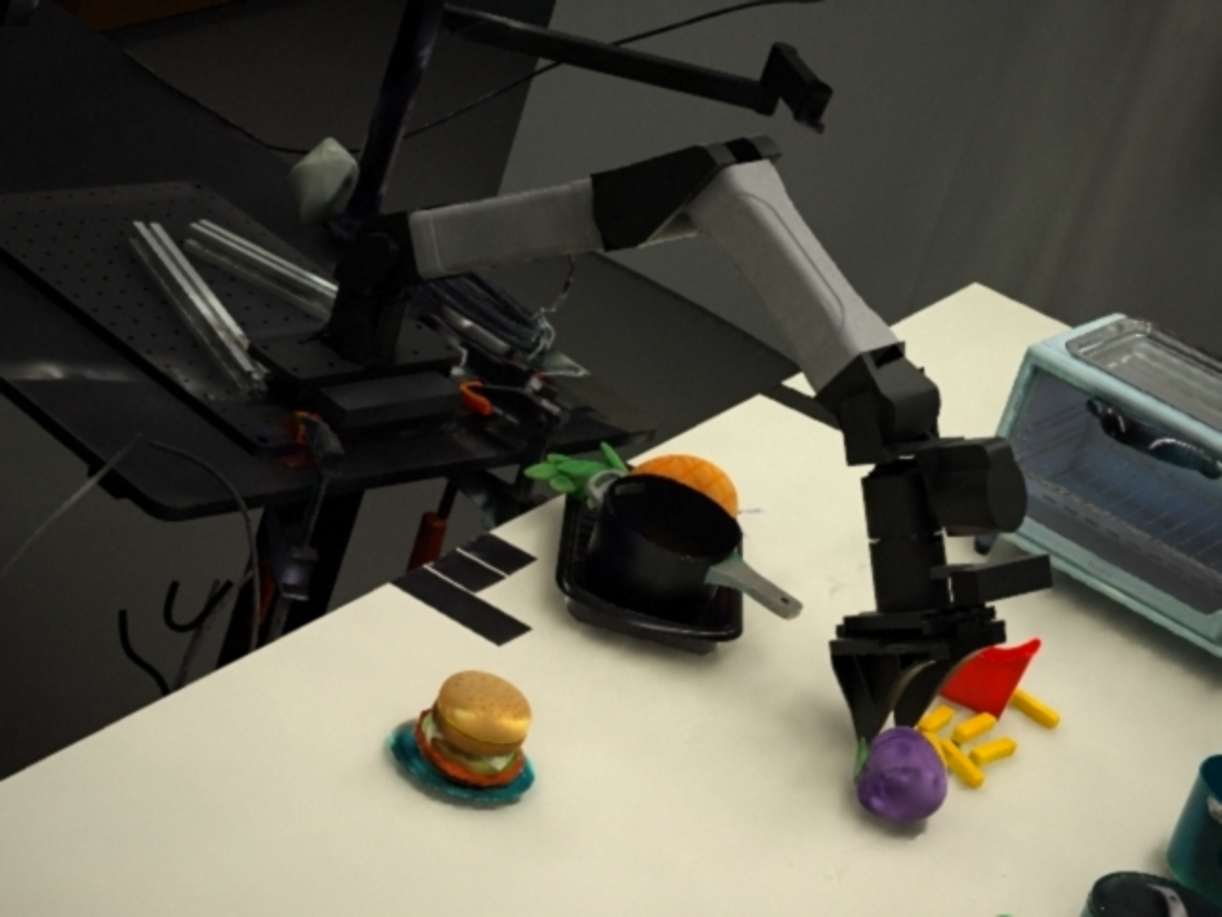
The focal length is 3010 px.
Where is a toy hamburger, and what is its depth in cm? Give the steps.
Position in the image: (497, 713)
Edges: (443, 684), (528, 726)
Apparent span = √((528 - 443)² + (726 - 684)²) = 95 px
True span ≈ 6.6 cm
Depth = focal length × true span / apparent span = 3010 × 6.6 / 95 = 209.1 cm
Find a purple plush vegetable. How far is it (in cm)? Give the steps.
Position in the image: (898, 780)
Edges: (901, 725), (901, 821)
Apparent span = 821 - 725 = 96 px
True span ≈ 7.3 cm
Depth = focal length × true span / apparent span = 3010 × 7.3 / 96 = 228.9 cm
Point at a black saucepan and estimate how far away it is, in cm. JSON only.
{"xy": [657, 560], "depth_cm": 233.2}
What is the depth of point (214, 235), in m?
2.72
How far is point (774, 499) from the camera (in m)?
2.68
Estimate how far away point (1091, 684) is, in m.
2.54
